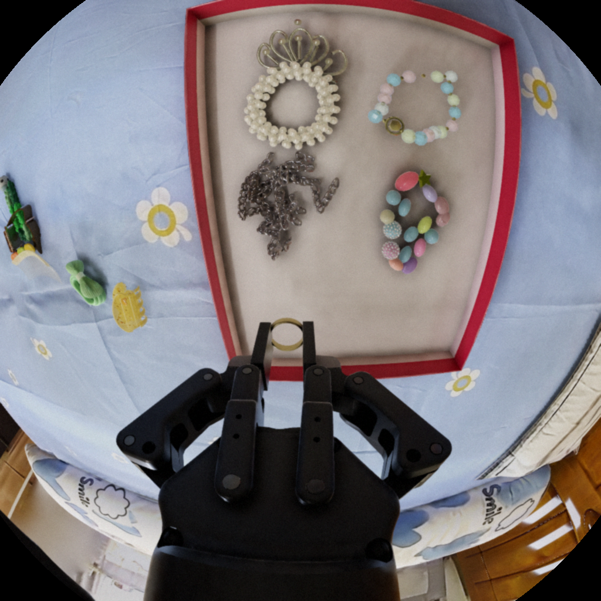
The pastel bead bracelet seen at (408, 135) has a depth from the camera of 11.1cm.
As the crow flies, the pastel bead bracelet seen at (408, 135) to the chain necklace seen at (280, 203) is 8.8cm.
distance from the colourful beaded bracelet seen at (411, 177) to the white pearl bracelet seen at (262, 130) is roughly 9.4cm
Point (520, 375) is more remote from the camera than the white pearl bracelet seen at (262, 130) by 12.4cm.
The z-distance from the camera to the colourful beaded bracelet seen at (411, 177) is 13.5cm.
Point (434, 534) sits 39.0cm from the camera.
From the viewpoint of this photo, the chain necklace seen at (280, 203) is 15.2cm away.
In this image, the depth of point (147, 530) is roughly 42.5cm.
